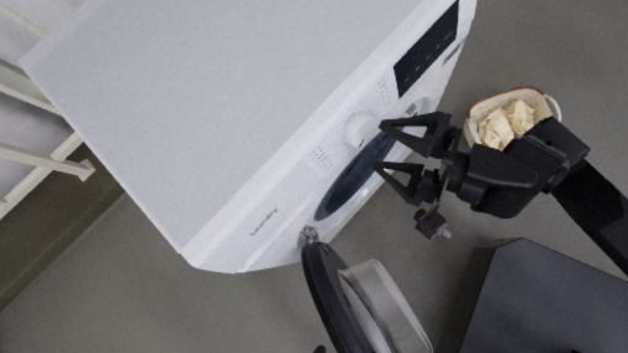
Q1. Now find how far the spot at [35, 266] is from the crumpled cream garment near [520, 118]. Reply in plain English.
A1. I get 201.8 cm.

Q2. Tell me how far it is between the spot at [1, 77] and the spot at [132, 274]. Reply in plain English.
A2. Roughly 83.0 cm in a straight line.

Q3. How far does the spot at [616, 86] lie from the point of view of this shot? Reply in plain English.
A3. It's about 115.2 cm away.

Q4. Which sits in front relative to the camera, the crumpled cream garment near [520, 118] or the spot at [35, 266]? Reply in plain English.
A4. Going with the crumpled cream garment near [520, 118].

